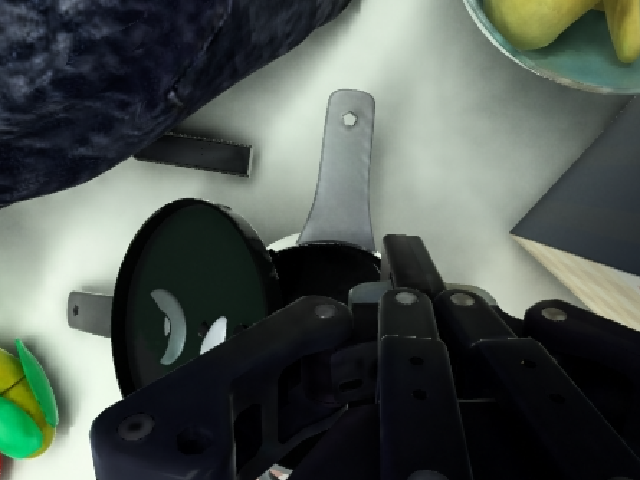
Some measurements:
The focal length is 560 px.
| the toy corn at (x=0, y=395) depth (from camera) | 31.9cm. |
| sensor-to-spot at (x=10, y=266) distance | 34.5cm. |
| deeper of the spot at (x=62, y=196) and the spot at (x=183, y=59) | The spot at (x=62, y=196). |
| depth to the spot at (x=455, y=9) | 33.2cm. |
| camera range to the spot at (x=494, y=66) | 33.7cm. |
